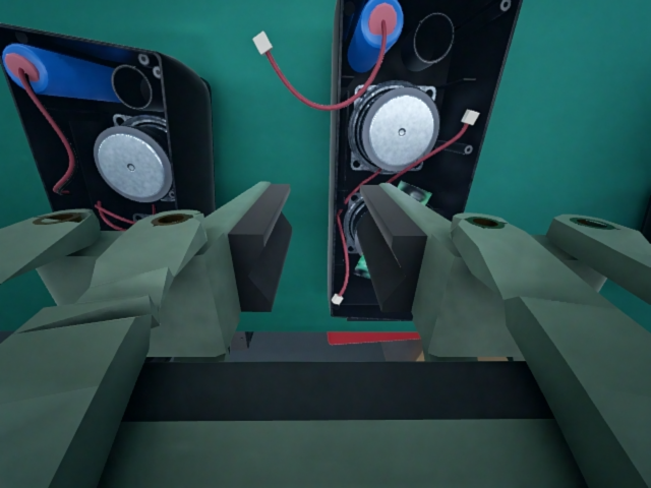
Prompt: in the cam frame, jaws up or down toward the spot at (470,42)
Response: Up

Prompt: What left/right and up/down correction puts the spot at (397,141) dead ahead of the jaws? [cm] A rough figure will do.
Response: Right: 5 cm; up: 2 cm

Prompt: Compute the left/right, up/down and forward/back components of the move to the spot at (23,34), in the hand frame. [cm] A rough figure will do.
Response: Left: 16 cm; up: 8 cm; forward: 7 cm

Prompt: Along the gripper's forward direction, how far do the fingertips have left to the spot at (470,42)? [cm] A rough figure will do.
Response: 10 cm

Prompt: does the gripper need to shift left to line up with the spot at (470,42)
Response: Nope

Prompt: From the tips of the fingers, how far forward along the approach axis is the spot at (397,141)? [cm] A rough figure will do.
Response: 9 cm

